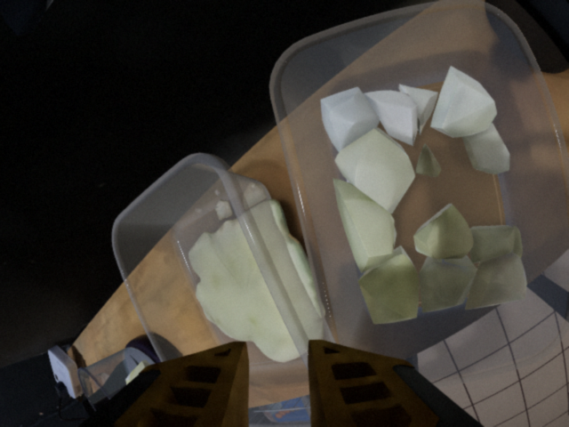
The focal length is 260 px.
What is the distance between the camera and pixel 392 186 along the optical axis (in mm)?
124

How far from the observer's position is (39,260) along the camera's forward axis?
0.15 meters

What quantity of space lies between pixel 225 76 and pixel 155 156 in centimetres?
6.6

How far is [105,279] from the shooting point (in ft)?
0.90

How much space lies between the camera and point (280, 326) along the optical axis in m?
0.17

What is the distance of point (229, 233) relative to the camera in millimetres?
182

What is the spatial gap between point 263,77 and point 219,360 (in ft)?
0.47

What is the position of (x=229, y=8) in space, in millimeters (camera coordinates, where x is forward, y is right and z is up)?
(87, -23, 86)

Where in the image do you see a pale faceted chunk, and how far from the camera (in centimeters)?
(359, 164), 12.6 centimeters

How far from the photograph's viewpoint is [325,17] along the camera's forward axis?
4.62 inches

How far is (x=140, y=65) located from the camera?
8.8 centimetres

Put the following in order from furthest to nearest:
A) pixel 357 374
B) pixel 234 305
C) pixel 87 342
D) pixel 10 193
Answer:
pixel 87 342 → pixel 234 305 → pixel 10 193 → pixel 357 374

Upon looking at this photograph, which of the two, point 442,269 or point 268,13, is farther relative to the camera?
point 442,269

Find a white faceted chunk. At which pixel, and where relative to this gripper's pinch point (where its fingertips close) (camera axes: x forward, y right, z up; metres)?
[467, 115], offset (0.022, 0.097, 0.099)

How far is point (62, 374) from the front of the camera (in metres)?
0.34

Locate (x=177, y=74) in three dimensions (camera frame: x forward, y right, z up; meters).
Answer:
(0.105, -0.050, 0.065)

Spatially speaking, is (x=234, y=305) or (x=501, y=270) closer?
(x=501, y=270)

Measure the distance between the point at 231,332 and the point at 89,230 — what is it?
0.454ft

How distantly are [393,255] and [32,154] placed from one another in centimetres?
19.1
